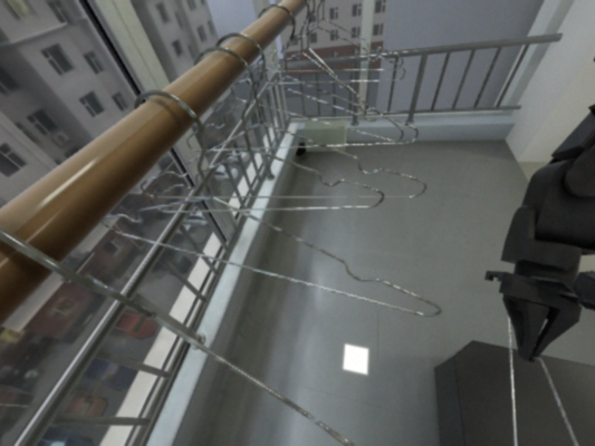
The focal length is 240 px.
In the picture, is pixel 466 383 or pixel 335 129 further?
pixel 335 129

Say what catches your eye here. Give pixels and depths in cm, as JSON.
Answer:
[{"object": "metal balcony railing", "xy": [83, 359], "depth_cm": 54.0}]

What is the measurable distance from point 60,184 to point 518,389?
106.4 cm

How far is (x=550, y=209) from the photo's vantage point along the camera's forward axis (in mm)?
317

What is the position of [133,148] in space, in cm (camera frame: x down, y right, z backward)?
(-3.5, -7.9, -11.0)

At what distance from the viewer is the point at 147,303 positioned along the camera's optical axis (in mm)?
709

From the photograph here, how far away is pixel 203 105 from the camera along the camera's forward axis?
0.516ft

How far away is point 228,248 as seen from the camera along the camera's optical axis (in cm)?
119.0

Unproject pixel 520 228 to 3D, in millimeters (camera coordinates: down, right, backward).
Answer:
(6, 297, -339)

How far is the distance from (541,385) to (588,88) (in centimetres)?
147.8

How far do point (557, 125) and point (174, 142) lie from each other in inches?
81.13

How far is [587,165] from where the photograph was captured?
0.963 ft

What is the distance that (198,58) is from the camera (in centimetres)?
18.4

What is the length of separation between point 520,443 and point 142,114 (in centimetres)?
103.8

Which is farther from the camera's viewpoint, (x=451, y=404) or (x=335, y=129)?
(x=335, y=129)

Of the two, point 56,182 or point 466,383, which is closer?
point 56,182

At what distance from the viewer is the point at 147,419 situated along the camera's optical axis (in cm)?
76.2

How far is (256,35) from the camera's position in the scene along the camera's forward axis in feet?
0.753
